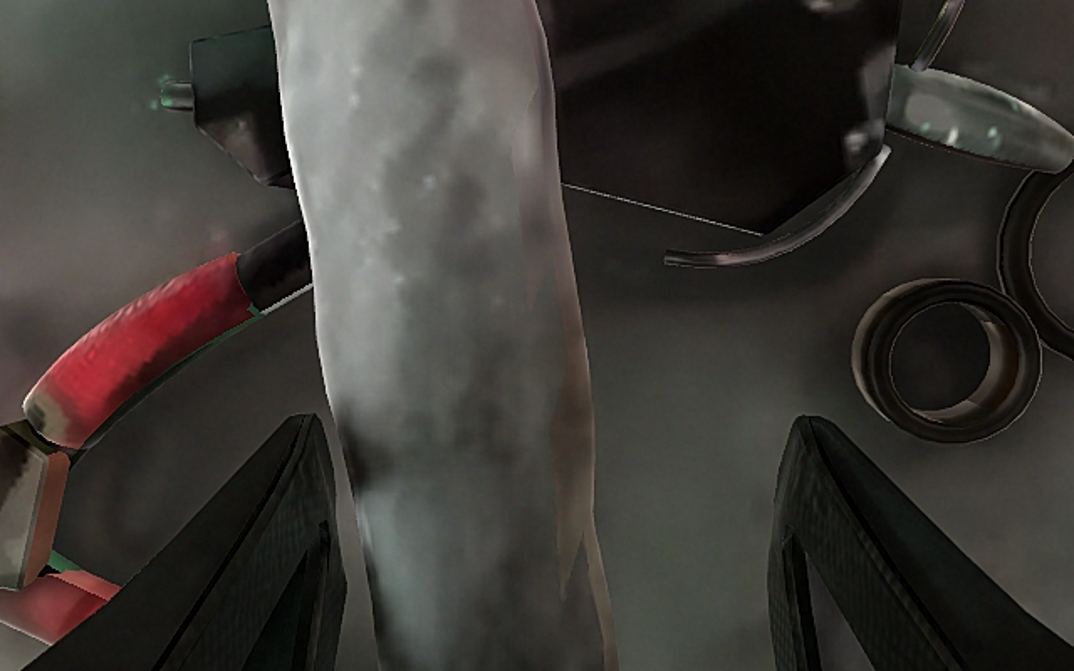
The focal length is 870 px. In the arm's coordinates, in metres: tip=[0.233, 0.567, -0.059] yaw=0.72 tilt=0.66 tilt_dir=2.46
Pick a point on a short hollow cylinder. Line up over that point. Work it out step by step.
Short hollow cylinder: at (1007, 373)
Where the gripper would land: (559, 441)
Offset right in the picture ≈ 0.076 m
Offset up in the picture ≈ 0.003 m
Picture right, in the arm's axes = (cos(yaw), sin(yaw)) = (cos(0.72), sin(0.72)) = (0.752, 0.659)
Picture up, in the arm's axes = (-sin(yaw), cos(yaw)) = (-0.659, 0.752)
Move = offset right × picture right + offset up × picture up = 0.076 × (0.752, 0.659) + 0.003 × (-0.659, 0.752) = (0.055, 0.052) m
Target = tip + move = (0.233, 0.567) + (0.055, 0.052) = (0.288, 0.619) m
Length of the move = √(0.055² + 0.052²) = 0.076 m
Lined up to begin with (within 0.02 m)? 0.076 ≥ 0.02, so no
